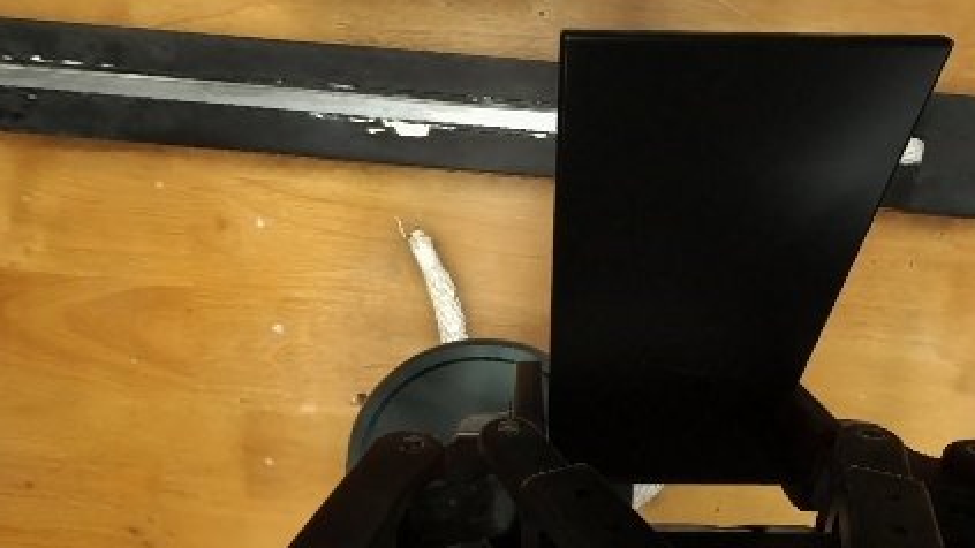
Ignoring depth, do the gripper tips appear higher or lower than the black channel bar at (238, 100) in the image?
lower
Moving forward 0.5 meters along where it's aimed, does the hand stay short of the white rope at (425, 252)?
no
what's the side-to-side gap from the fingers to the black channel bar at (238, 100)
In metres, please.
0.222 meters left
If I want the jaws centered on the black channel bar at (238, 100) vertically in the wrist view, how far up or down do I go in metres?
0.081 meters up
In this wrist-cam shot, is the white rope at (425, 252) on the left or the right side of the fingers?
left
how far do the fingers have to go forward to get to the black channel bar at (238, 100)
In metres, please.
0.268 meters
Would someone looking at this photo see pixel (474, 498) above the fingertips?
no
